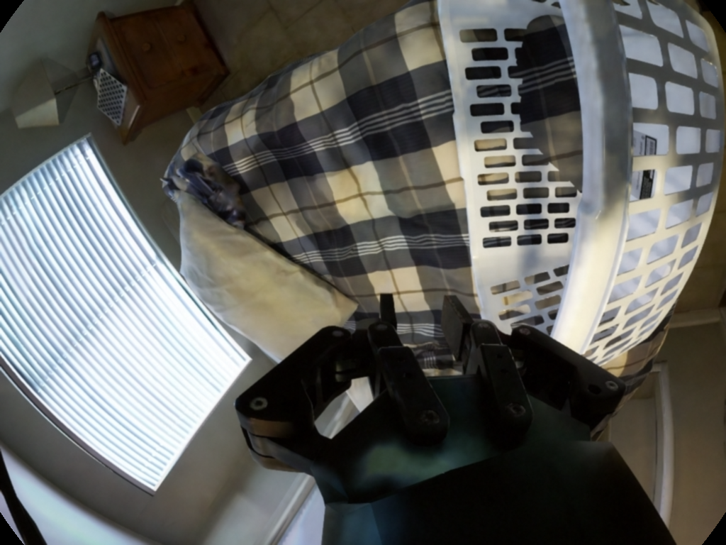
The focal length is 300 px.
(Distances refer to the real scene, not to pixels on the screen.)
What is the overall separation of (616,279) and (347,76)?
58.5cm

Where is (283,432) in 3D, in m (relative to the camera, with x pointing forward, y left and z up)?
(0.074, 0.022, -0.045)

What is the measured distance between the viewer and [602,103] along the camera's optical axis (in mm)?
99

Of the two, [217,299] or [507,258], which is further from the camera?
[217,299]

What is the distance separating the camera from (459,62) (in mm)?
387

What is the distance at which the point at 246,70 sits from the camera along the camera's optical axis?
1.30 m

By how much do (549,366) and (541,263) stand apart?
1.753 feet

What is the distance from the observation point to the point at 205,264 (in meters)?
0.95

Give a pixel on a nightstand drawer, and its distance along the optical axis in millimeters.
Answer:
[144, 44], 864 millimeters

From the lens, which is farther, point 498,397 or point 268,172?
point 268,172

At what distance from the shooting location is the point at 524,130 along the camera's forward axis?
0.44 m

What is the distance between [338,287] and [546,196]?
2.230ft

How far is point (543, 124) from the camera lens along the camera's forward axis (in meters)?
0.42

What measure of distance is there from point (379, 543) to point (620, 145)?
18.6cm

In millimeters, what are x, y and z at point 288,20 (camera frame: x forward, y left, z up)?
(1029, 351, 1181)

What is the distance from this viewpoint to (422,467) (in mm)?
60

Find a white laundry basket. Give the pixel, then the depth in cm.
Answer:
[649, 150], 25.2 cm

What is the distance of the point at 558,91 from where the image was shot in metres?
0.36

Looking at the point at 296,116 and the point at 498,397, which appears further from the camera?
the point at 296,116

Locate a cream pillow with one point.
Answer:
[258, 292]

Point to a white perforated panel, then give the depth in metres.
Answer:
(110,89), 0.864 metres
